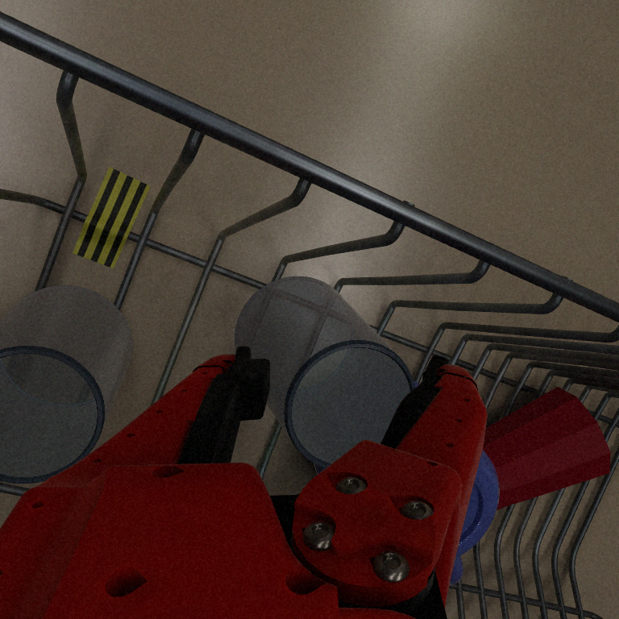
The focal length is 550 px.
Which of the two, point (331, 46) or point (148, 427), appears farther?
point (331, 46)

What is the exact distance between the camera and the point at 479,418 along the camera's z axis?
0.397 ft

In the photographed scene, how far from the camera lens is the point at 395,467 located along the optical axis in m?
0.086

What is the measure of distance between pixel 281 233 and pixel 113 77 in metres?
0.116

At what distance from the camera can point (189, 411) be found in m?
0.122

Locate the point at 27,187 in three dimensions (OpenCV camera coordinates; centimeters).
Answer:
(-9.7, -4.2, 19.0)

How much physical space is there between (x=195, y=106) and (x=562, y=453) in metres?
0.197

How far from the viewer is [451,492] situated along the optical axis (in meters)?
0.082

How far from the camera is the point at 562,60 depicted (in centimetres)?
23.8

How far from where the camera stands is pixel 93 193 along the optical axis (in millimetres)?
196

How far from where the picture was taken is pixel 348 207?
223 millimetres

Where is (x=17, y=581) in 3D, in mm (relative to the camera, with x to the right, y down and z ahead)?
(-39, 36, 73)

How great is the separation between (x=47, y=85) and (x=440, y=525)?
0.187m

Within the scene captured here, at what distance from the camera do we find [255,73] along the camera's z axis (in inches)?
8.03

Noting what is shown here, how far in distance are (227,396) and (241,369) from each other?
0.054ft

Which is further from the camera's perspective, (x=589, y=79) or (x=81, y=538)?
(x=589, y=79)

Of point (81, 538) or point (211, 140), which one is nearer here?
point (81, 538)
